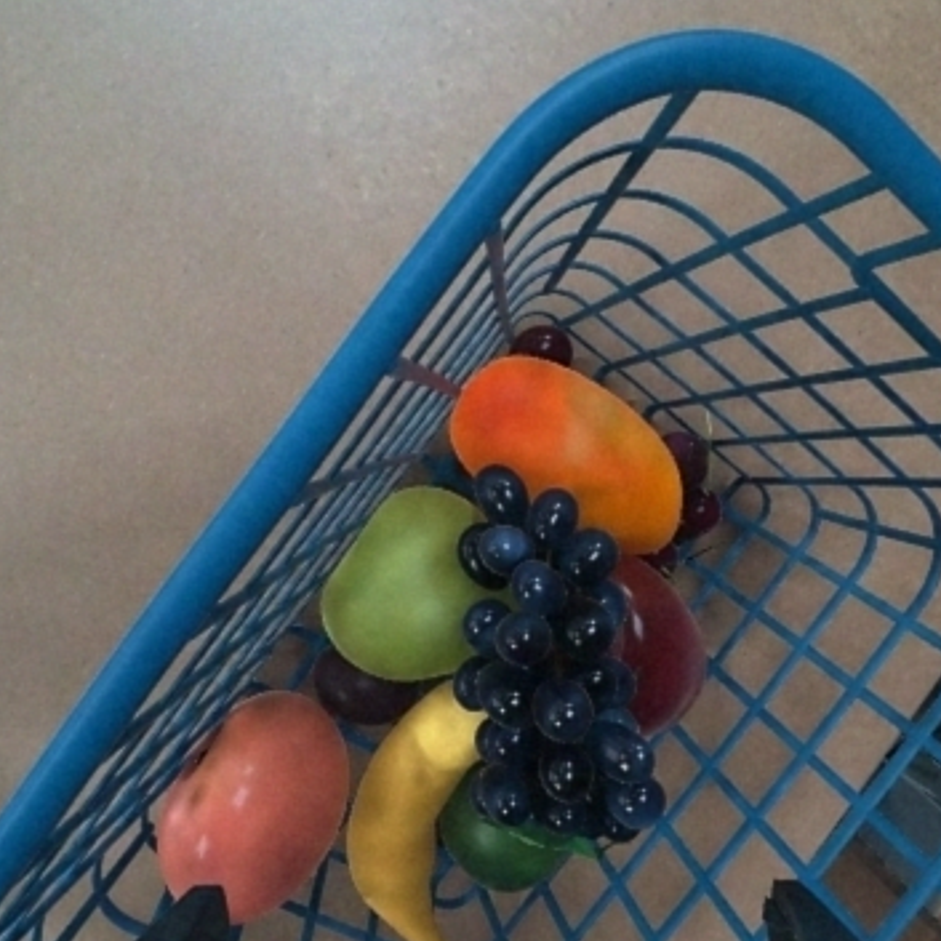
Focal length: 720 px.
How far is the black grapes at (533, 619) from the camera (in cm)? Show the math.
Real size ≈ 12.7 cm
Edges: (505, 466), (578, 855)
Size in the image = √((578 - 505)² + (855 - 466)²) = 396 px
Depth = focal length × real size / size in the image = 720 × 12.7 / 396 = 23.1 cm
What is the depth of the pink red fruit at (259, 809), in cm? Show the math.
Real size ≈ 6.0 cm
Edges: (186, 761), (324, 853)
Size in the image = √((324 - 186)² + (853 - 761)²) = 166 px
Depth = focal length × real size / size in the image = 720 × 6.0 / 166 = 26.0 cm
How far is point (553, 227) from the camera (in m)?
0.299
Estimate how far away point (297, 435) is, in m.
0.125
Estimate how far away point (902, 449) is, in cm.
36.0
